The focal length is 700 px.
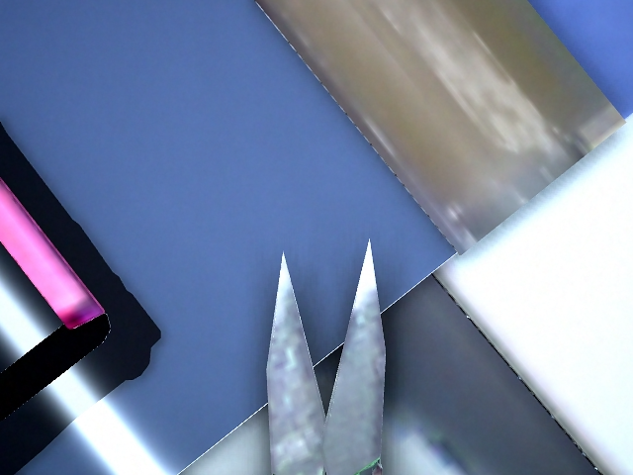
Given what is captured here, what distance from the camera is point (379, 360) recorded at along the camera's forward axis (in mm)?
118

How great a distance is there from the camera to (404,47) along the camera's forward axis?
12.4 cm

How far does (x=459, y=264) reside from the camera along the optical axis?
0.415ft

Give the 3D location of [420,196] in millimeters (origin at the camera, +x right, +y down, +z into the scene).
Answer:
(18, -7, 123)

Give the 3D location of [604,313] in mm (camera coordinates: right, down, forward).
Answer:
(52, 14, 126)

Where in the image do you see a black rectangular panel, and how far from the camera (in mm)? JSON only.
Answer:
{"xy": [91, 336], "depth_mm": 123}

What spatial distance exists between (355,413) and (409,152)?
0.151 feet

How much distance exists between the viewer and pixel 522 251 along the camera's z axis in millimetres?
126

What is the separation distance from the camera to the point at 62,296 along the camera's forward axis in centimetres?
12.1

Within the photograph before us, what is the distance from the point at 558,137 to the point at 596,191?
13 millimetres

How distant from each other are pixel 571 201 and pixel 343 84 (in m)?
0.046

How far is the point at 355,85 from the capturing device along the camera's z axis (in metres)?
0.124

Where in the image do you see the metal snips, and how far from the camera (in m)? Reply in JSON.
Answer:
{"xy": [353, 393], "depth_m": 0.118}

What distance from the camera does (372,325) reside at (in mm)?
118

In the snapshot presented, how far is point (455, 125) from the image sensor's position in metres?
0.124

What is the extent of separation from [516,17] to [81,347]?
0.318ft
